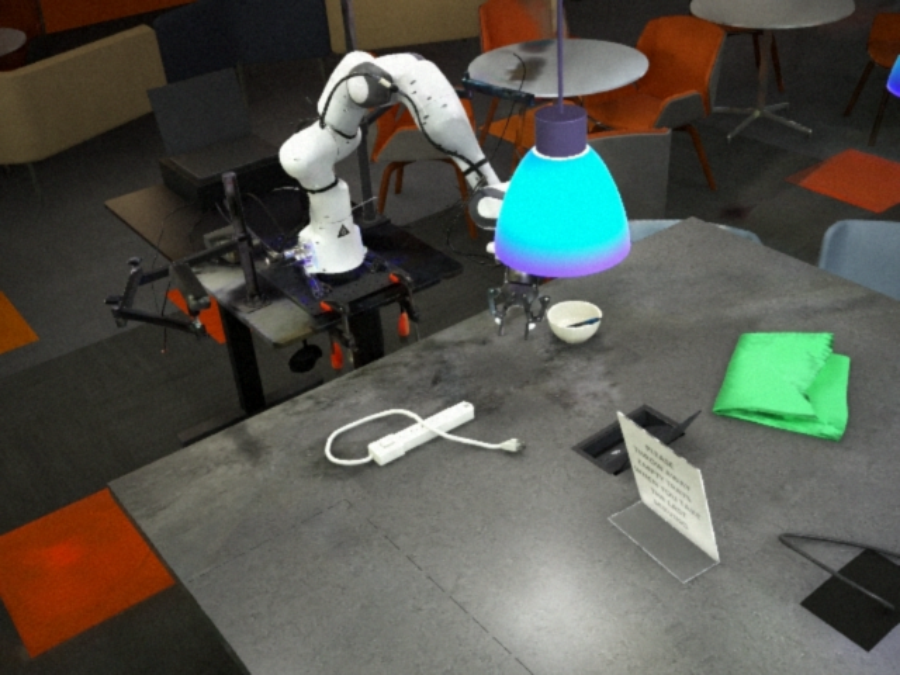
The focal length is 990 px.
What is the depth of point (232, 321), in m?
3.587
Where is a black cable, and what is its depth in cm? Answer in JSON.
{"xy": [841, 542], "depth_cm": 179.5}
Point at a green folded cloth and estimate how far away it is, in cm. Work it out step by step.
Position in the image: (761, 370)
Endpoints: (728, 363), (846, 390)
Span in the image = sqrt((846 - 728)^2 + (390 - 363)^2) = 121 px
Physical span ≈ 25.6 cm
Depth = focal length * physical span / span in the image = 990 * 25.6 / 121 = 209.5 cm
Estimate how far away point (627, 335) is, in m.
2.435
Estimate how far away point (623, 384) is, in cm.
226.2
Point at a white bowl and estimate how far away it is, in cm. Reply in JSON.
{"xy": [558, 324], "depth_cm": 246.6}
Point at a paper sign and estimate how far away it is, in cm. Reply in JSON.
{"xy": [675, 498], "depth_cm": 177.3}
